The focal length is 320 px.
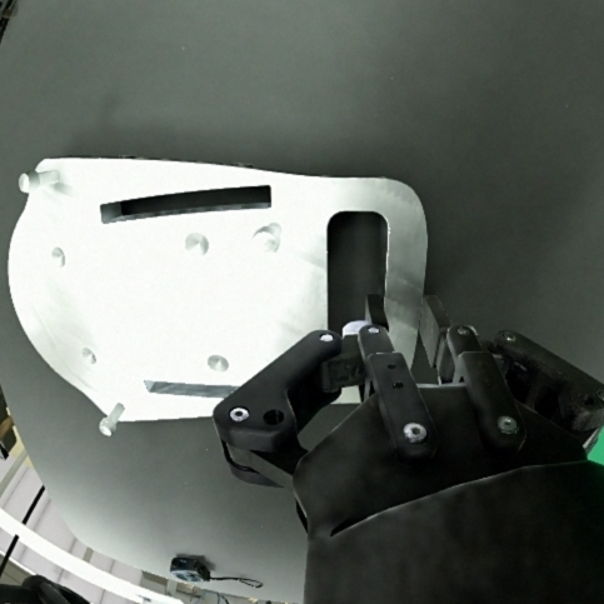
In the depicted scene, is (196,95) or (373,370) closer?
(373,370)

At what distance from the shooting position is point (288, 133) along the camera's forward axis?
5.87 inches

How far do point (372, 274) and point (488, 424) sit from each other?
0.121 m

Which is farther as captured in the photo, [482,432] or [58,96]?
[58,96]

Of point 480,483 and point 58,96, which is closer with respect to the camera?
point 480,483

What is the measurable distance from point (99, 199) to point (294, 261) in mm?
111

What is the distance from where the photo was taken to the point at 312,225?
0.470ft

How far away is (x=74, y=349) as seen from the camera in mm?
186

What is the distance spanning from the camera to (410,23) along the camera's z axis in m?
0.118

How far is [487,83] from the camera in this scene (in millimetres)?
128

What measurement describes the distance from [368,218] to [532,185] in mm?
106

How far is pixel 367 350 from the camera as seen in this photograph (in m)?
0.109

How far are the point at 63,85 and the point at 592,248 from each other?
1.237ft

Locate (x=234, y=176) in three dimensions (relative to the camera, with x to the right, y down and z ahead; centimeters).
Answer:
(-3.1, -5.6, 13.6)

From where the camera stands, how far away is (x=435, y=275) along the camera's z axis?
177 millimetres

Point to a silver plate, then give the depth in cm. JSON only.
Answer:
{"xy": [216, 319], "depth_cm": 16.7}

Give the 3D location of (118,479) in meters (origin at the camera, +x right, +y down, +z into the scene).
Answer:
(-0.213, 0.199, 0.287)

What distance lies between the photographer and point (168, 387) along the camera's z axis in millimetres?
200
